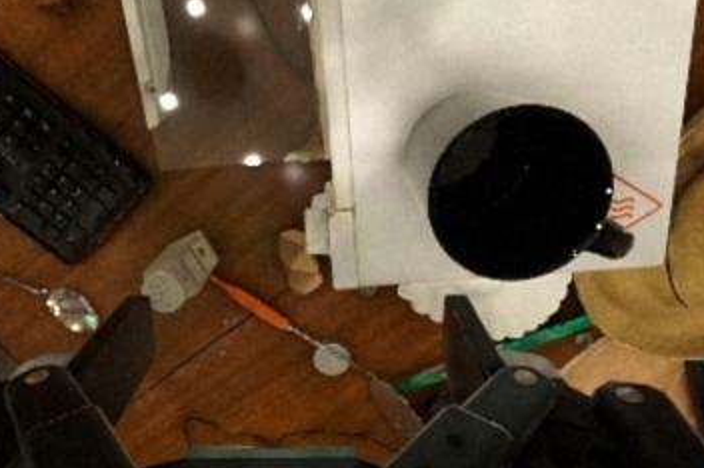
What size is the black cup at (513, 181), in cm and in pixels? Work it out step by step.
Real size ≈ 8.5 cm
Edges: (418, 203), (609, 159)
Apparent size = sqrt((609 - 418)^2 + (203 - 159)^2) = 196 px
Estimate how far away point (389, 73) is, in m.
0.305
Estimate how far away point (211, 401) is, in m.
0.618
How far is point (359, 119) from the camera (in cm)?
31.3
